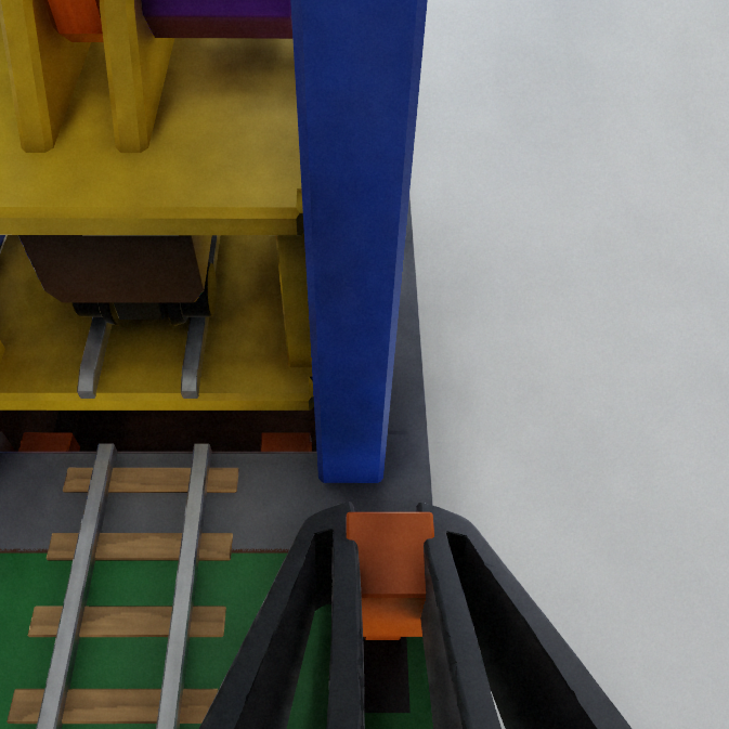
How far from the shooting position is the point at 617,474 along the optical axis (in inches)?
7.93

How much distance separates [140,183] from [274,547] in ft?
0.218

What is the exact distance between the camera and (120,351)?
136mm

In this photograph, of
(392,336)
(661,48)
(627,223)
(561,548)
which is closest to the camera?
(392,336)

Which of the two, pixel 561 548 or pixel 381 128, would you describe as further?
pixel 561 548

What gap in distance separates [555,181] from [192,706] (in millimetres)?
215

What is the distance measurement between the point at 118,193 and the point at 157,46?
0.086 ft

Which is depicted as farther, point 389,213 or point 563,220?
point 563,220

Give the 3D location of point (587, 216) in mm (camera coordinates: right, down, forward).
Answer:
(76, -51, 259)

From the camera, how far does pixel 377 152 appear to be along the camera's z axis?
7.8 centimetres

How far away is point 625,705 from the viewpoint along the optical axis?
0.551ft

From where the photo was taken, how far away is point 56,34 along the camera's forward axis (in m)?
0.105

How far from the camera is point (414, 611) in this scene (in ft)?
0.335

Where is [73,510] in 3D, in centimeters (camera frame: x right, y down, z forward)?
(-5.3, 2.6, 13.5)

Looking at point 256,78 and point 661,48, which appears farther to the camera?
point 661,48

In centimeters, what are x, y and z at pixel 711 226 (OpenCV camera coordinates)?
(11.7, -4.6, 25.8)

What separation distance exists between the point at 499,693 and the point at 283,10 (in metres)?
0.091

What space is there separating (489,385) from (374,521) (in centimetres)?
12.0

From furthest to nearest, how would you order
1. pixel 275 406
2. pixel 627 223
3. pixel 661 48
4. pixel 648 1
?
pixel 648 1, pixel 661 48, pixel 627 223, pixel 275 406

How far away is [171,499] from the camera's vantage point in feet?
0.450

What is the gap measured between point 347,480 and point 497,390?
0.090 metres

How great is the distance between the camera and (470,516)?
19.3 cm

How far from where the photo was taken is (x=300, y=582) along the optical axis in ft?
0.307
